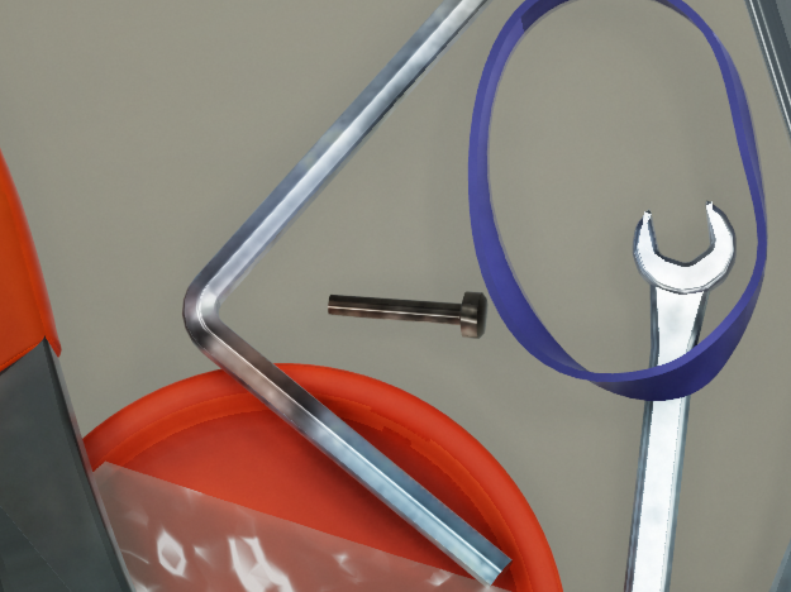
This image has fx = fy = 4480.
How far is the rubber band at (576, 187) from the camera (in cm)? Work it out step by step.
Physical span ≈ 3.3 cm
Endpoints: (468, 187), (762, 187)
Apparent span = 762 − 468 = 294 px
Distance from the camera = focal length × physical span / apparent span = 4480 × 3.3 / 294 = 50.3 cm
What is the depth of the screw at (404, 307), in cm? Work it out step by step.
Physical span ≈ 1.8 cm
Endpoints: (329, 299), (487, 316)
Apparent span = √((487 − 329)² + (316 − 299)²) = 159 px
Distance from the camera = focal length × physical span / apparent span = 4480 × 1.8 / 159 = 50.7 cm
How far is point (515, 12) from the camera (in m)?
0.514
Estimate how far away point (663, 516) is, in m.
0.499
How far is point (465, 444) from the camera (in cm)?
49.9
